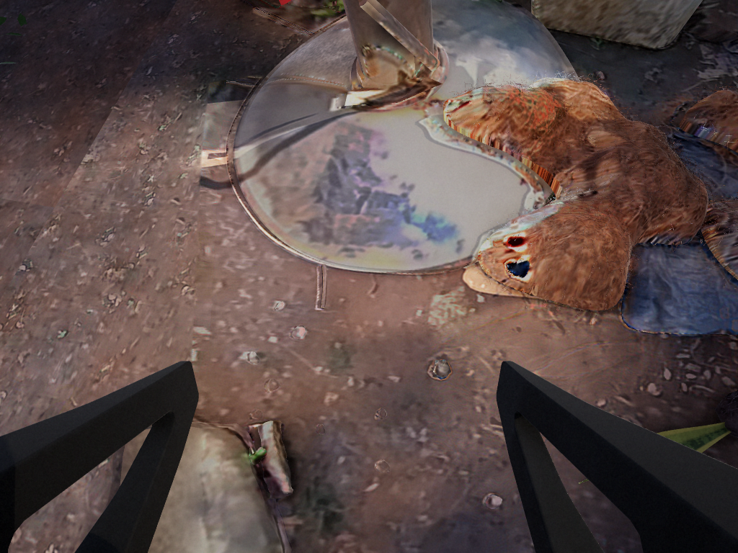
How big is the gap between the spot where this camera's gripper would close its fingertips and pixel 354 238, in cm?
45.1

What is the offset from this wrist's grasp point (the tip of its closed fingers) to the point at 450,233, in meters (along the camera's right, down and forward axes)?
(0.112, -0.086, 0.417)

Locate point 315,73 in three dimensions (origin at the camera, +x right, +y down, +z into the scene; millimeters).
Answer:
(-84, -319, 650)

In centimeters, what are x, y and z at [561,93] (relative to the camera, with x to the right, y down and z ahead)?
(23.8, -22.5, 51.1)

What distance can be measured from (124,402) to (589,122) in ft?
1.907

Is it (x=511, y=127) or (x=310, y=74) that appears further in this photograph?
(x=310, y=74)

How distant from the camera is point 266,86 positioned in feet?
2.347

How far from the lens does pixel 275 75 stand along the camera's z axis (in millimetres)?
715

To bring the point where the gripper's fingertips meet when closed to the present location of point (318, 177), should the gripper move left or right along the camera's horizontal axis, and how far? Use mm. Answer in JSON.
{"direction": "left", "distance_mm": 64}

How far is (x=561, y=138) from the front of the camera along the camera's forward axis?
0.521 m

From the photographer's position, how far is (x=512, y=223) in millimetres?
507

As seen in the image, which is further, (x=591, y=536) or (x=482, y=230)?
(x=482, y=230)

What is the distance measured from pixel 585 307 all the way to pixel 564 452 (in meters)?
0.457

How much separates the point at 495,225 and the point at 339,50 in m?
0.378

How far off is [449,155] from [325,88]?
22.5cm

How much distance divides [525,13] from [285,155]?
1.475ft

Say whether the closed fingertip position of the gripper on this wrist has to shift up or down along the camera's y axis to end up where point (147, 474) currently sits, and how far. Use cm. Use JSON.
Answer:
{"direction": "down", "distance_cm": 1.8}

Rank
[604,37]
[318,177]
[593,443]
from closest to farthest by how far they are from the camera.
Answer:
1. [593,443]
2. [318,177]
3. [604,37]

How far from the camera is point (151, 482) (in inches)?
3.92

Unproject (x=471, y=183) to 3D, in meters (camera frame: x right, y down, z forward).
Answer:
(0.134, -0.121, 0.541)

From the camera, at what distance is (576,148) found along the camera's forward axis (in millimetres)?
515

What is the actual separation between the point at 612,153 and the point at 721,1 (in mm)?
362

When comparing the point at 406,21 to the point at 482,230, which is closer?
the point at 406,21

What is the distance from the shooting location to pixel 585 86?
50.4 centimetres

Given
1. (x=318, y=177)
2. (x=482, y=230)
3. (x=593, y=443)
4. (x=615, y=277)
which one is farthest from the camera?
(x=318, y=177)

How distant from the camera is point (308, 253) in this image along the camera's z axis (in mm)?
591

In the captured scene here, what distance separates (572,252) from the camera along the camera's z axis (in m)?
0.440
